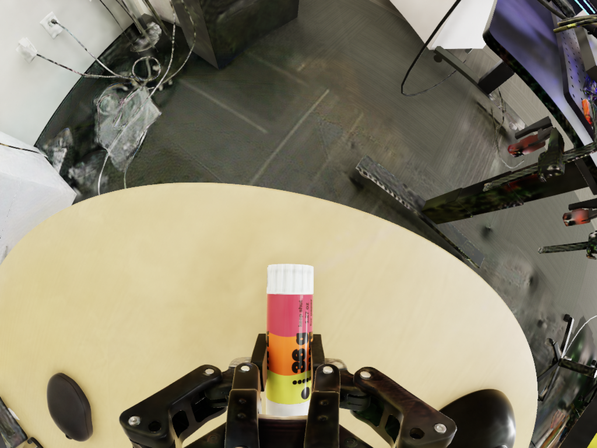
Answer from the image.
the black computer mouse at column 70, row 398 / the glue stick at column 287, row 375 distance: 10.5 inches
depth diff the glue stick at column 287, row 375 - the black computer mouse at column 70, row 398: -1.1 inches
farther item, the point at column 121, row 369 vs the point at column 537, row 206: The point at column 537, row 206
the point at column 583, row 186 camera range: 10.6 inches
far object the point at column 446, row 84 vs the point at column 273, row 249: The point at column 446, row 84
